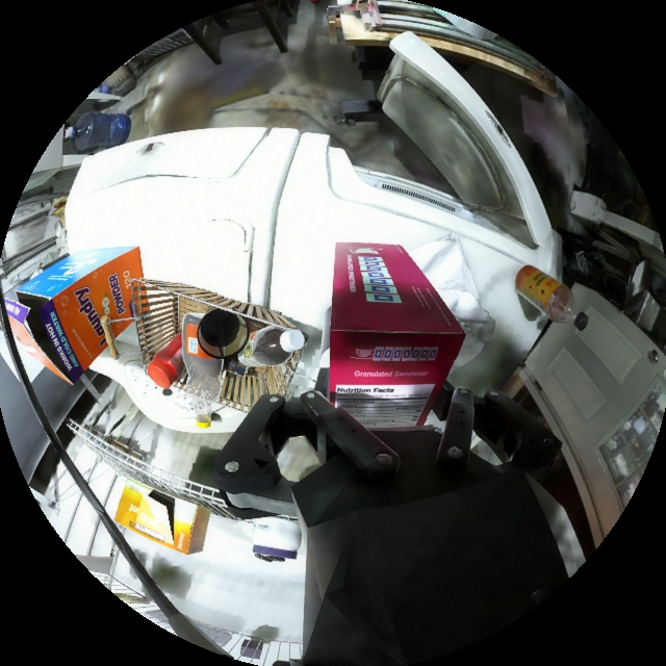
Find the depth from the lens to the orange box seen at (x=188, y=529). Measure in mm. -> 291 mm
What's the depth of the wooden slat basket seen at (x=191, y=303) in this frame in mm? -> 419 mm
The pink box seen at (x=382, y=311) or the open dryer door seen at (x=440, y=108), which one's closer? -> the pink box
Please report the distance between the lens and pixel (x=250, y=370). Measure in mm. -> 527 mm
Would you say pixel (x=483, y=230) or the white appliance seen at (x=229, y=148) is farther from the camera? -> pixel (x=483, y=230)
